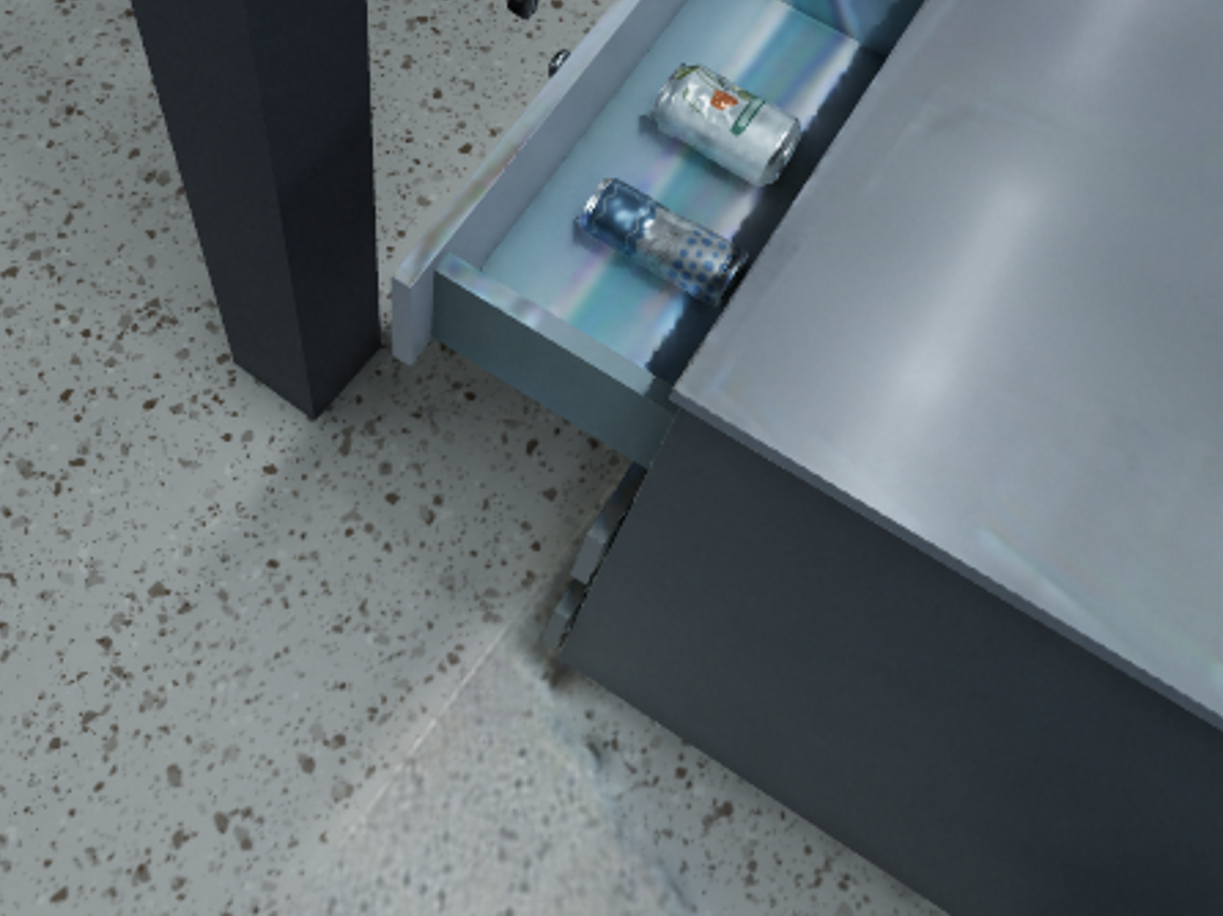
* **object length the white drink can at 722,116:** 12.3 cm.
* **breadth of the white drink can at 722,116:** 6.2 cm.
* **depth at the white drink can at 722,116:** 104.2 cm.
